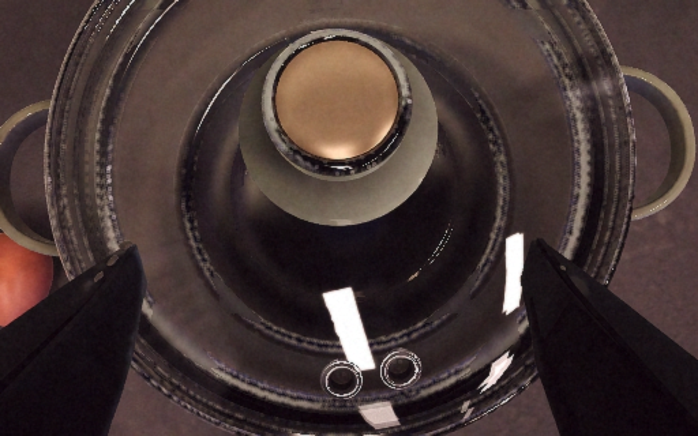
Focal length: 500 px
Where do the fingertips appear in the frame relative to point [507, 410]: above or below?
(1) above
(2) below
(1) above
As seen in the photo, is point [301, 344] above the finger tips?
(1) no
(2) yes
(1) no
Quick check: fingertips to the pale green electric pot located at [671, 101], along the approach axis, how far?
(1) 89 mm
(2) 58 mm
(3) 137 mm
(3) 137 mm
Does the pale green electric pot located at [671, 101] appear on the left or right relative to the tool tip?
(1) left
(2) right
(2) right
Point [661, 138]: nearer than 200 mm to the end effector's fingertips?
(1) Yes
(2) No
(2) No
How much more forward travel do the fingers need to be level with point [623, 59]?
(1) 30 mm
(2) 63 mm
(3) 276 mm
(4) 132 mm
(3) 276 mm
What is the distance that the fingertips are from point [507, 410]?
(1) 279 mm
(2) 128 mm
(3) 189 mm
(1) 279 mm
